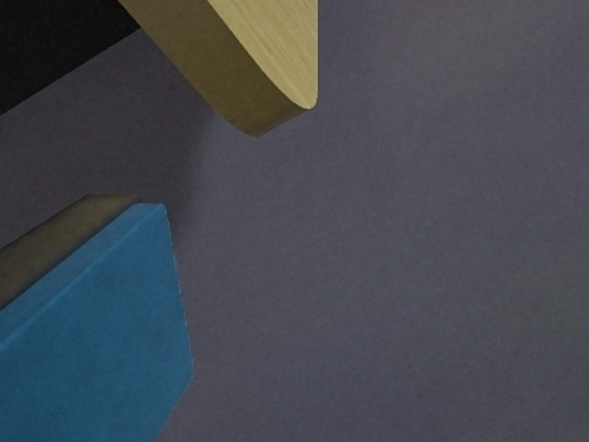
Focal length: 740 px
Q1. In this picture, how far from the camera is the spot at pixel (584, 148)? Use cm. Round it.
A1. Roughly 24 centimeters.

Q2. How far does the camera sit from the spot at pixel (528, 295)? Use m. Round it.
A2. Close to 0.21 meters.

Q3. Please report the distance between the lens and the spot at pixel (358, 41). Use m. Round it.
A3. Its depth is about 0.37 meters.

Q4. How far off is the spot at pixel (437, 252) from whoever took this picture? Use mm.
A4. It's roughly 250 millimeters from the lens.

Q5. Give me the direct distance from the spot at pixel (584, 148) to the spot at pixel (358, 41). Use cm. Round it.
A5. Around 16 centimeters.

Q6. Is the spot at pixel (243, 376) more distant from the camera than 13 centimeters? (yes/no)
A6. Yes.

